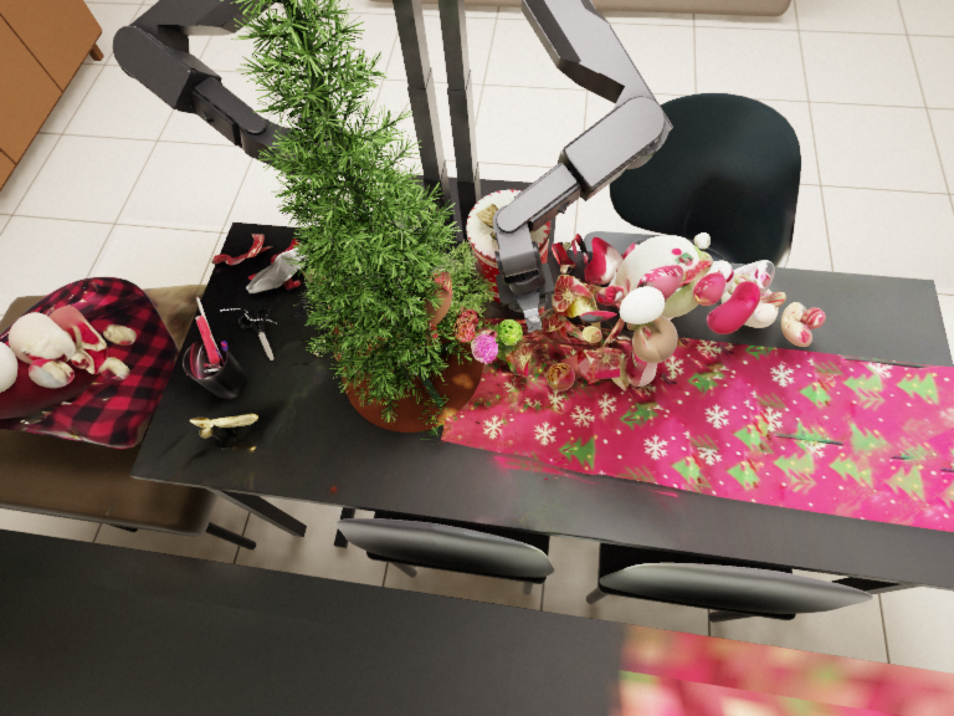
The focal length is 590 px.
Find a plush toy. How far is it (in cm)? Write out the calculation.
Position in the image: (29, 385)
Edge pixels: (34, 313), (67, 400)
Apparent size = sqrt((67 - 34)^2 + (400 - 313)^2) = 93 px
Physical size: about 19.1 cm
Distance = focal length * physical size / apparent size = 590 * 19.1 / 93 = 121.2 cm
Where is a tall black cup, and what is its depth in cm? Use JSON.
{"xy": [200, 359], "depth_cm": 115.9}
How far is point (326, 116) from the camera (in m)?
0.58
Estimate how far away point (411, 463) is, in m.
1.12
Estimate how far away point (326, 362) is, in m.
1.22
